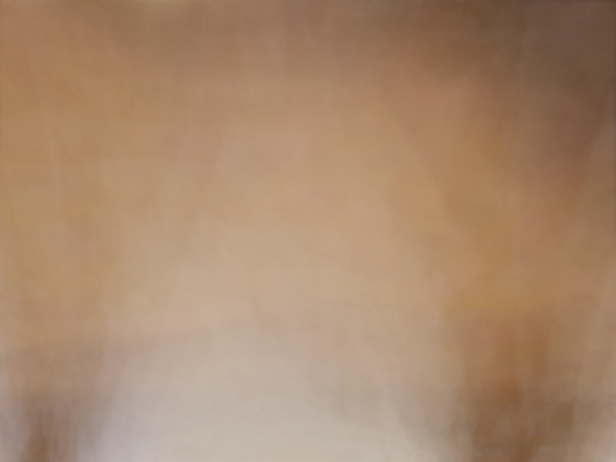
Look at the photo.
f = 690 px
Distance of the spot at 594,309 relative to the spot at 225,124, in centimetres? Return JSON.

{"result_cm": 2.4}

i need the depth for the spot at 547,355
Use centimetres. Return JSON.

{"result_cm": 4.4}

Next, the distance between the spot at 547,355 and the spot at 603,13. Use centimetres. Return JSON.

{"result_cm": 2.6}

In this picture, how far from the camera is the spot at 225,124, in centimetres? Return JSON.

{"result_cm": 2.8}

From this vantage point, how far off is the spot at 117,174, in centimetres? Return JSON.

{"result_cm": 3.1}

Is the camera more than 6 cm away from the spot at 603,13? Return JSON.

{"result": false}

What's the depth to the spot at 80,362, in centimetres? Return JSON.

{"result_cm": 4.6}

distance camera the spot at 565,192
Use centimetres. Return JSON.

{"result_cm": 3.1}

